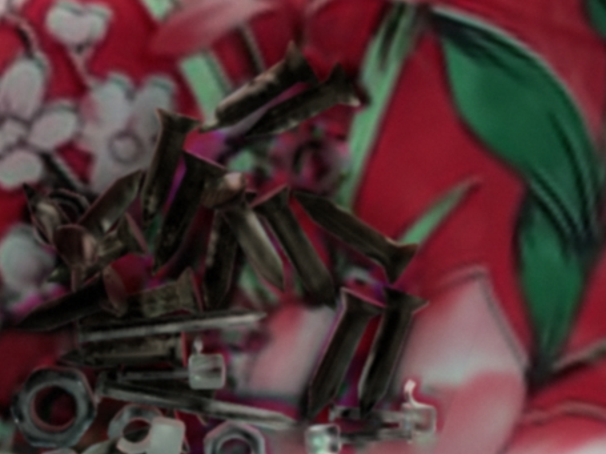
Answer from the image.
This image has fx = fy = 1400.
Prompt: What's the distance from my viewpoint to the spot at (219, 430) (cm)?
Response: 22.9

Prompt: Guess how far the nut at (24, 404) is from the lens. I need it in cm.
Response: 22.4

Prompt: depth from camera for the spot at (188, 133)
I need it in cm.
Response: 22.8

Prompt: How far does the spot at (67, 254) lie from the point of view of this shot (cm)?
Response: 22.0

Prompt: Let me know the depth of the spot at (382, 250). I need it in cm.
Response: 23.0

